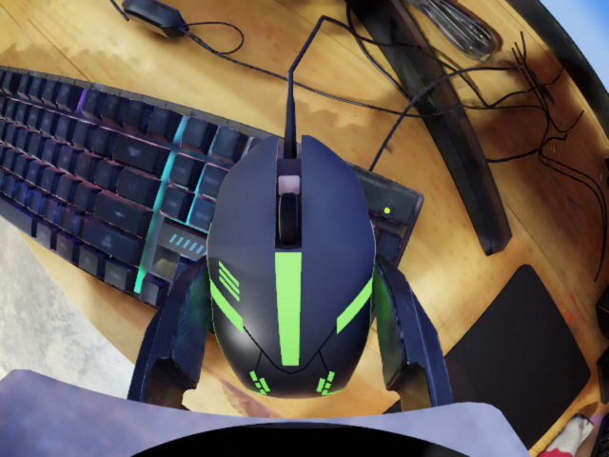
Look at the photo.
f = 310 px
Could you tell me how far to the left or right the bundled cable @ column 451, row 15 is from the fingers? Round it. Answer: 11 cm right.
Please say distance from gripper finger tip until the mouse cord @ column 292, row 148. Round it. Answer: ~4 cm.
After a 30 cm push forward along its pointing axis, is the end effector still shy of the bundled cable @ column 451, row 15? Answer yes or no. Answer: No.
